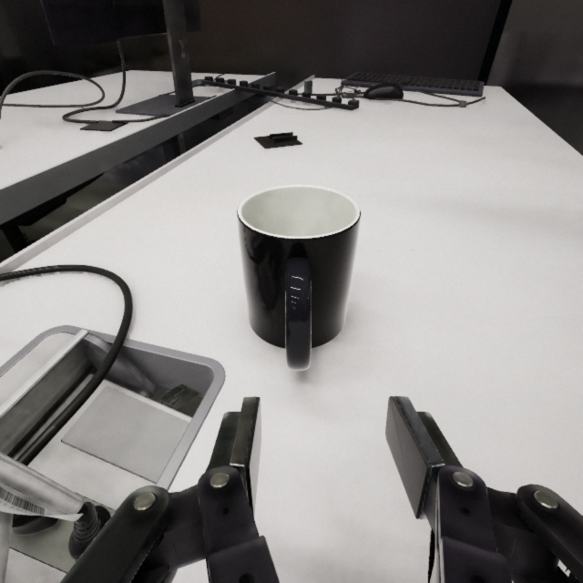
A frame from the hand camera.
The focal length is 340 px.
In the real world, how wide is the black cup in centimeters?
I'd estimate 7.7 centimeters.
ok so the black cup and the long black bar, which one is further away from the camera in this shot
The long black bar sits farther back.
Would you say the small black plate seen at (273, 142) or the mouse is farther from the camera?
The farther one is the mouse.
